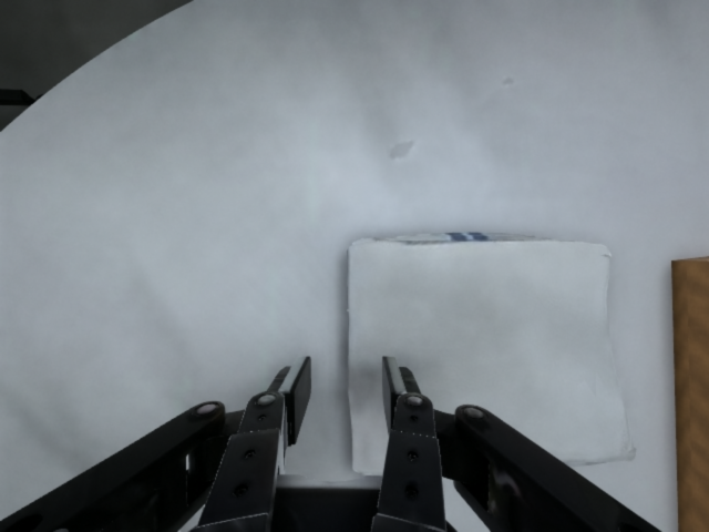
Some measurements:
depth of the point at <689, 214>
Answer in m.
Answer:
0.193
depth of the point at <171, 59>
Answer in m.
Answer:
0.137
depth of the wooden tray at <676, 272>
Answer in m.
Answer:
0.190
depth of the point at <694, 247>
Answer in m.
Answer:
0.195
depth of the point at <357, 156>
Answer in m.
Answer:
0.154
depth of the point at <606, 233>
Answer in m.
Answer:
0.182
